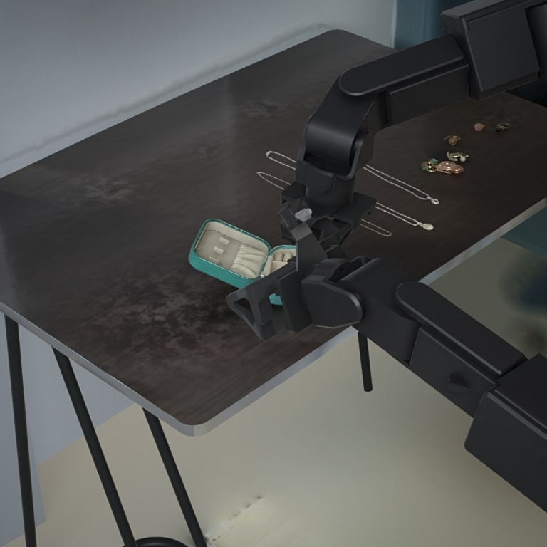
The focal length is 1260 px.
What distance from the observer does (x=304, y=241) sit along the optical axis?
1.40m

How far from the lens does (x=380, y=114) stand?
1.50m

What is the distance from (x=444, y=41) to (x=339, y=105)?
147mm

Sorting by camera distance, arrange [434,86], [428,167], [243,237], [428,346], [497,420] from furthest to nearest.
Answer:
[428,167], [243,237], [434,86], [428,346], [497,420]

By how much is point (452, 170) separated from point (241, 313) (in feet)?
1.76

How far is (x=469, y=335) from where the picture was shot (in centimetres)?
126.8

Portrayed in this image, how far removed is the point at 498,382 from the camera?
1.22m

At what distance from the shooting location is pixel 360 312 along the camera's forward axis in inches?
52.23

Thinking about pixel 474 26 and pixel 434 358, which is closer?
pixel 434 358

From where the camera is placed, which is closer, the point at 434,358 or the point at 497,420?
the point at 497,420

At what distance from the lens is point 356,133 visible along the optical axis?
144.6cm

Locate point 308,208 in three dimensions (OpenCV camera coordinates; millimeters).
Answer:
(39, -72, 1388)

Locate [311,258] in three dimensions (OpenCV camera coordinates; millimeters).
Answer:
(42, -17, 1406)

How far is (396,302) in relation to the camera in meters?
1.30

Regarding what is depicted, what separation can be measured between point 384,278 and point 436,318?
0.273 feet

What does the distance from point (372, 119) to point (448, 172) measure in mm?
398

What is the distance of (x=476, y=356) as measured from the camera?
1.25m

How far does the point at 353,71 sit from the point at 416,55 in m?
0.08

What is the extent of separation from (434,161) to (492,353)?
659 mm

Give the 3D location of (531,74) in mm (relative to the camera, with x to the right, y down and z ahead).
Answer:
(306, -236, 1497)

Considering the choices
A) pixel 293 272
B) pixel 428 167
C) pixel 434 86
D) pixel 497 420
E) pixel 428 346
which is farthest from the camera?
pixel 428 167

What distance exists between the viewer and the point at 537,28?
148.6cm

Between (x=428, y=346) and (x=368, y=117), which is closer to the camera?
(x=428, y=346)
